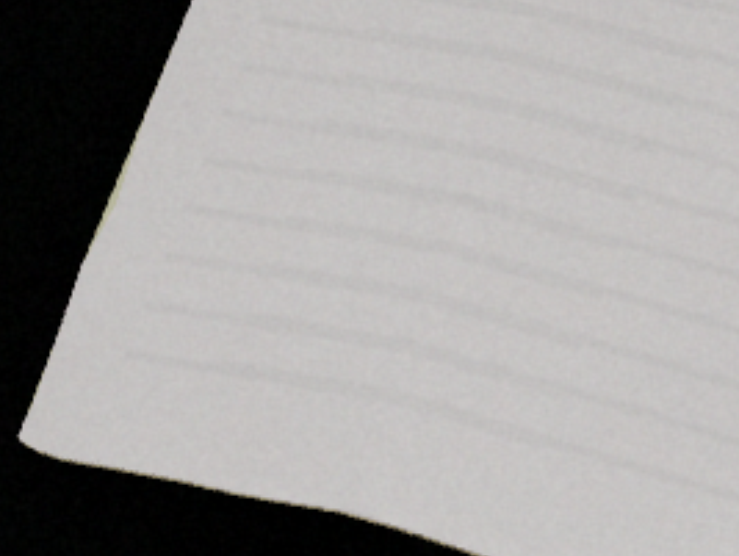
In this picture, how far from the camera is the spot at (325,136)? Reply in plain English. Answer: 31.5 inches, roughly.
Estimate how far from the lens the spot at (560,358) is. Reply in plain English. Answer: Around 30.6 inches.
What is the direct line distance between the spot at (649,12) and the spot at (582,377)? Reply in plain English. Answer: My estimate is 2.3 inches.
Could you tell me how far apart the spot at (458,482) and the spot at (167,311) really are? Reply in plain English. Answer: 2.0 inches
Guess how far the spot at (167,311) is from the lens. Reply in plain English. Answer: Roughly 31.1 inches from the viewpoint.
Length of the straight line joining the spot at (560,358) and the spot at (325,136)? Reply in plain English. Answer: I get 1.9 inches.
